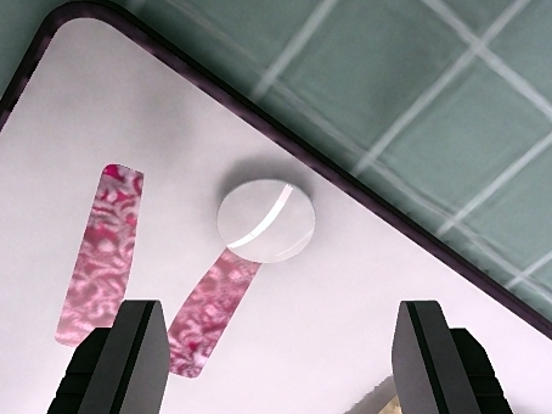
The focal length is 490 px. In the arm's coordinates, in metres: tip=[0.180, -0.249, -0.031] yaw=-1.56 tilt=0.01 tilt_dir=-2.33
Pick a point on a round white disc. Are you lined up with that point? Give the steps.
Round white disc: at (258, 214)
Spot straight below the gripper: (280, 217)
Gap right in the image ≈ -0.006 m
Gap up in the image ≈ 0.001 m
Image right, in the arm's axes = (cos(yaw), sin(yaw)) = (cos(-1.56), sin(-1.56)) = (0.011, -1.000)
Image up, in the arm's axes = (-sin(yaw), cos(yaw)) = (1.000, 0.011)
Move = gap right × image right + gap up × image up = -0.006 × (0.011, -1.000) + 0.001 × (1.000, 0.011) = (0.001, 0.006) m
Target = tip + move = (0.180, -0.249) + (0.001, 0.006) = (0.181, -0.243) m
Distance to move = √(0.001² + 0.006²) = 0.006 m
Lined up (within 0.02 m)? 0.006 < 0.02, so yes
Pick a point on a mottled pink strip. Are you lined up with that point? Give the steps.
Mottled pink strip: at (120, 200)
Spot straight below the gripper: (280, 217)
Gap right in the image ≈ -0.049 m
Gap up in the image ≈ -0.002 m
Image right, in the arm's axes = (cos(yaw), sin(yaw)) = (cos(-1.56), sin(-1.56)) = (0.011, -1.000)
Image up, in the arm's axes = (-sin(yaw), cos(yaw)) = (1.000, 0.011)
Move = gap right × image right + gap up × image up = -0.049 × (0.011, -1.000) + (-0.002) × (1.000, 0.011) = (-0.003, 0.049) m
Target = tip + move = (0.180, -0.249) + (-0.003, 0.049) = (0.177, -0.200) m
Distance to move = √((-0.003)² + 0.049²) = 0.049 m
Lined up (within 0.02 m)? 0.049 ≥ 0.02, so no
